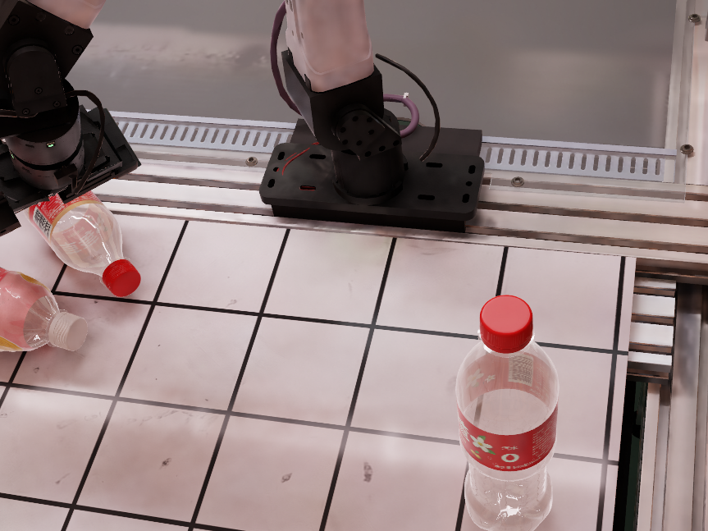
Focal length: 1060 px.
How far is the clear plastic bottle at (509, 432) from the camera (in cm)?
67.1
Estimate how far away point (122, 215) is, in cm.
101.3
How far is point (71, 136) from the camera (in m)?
0.78
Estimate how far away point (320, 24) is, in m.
0.79
